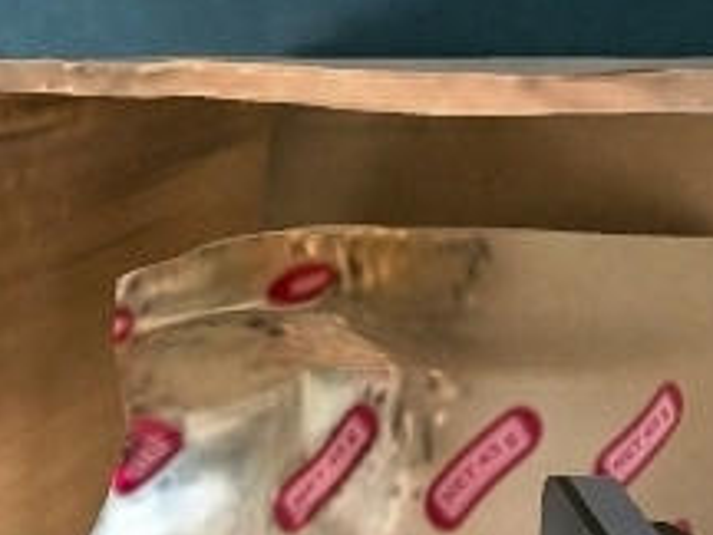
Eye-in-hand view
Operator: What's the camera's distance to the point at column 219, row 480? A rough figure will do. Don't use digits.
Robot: twenty centimetres
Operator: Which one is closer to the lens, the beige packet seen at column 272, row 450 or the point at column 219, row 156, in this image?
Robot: the beige packet seen at column 272, row 450
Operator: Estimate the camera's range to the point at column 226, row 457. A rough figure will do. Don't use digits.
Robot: twenty centimetres
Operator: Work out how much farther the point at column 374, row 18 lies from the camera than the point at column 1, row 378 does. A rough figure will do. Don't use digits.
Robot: nine centimetres
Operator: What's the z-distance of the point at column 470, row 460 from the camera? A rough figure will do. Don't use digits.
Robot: twenty-three centimetres
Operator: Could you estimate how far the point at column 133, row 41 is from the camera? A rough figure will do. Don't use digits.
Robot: thirty-one centimetres
